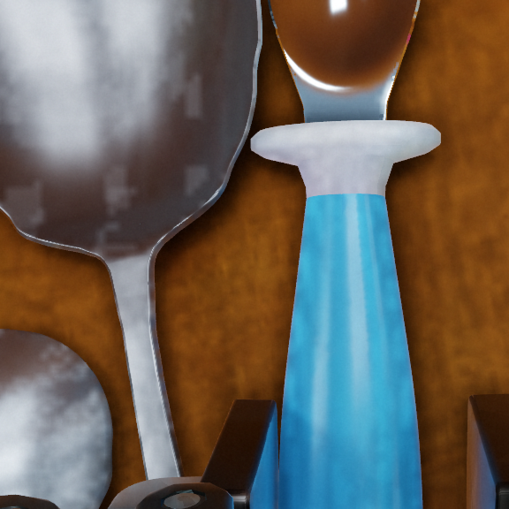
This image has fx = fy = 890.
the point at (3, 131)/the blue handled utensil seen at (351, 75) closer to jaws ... The blue handled utensil seen at (351, 75).
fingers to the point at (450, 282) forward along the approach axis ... 14 millimeters.
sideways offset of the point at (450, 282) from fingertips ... Right by 13 millimeters.
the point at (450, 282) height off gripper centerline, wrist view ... Up by 27 millimeters.
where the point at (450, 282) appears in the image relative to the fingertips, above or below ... Above.
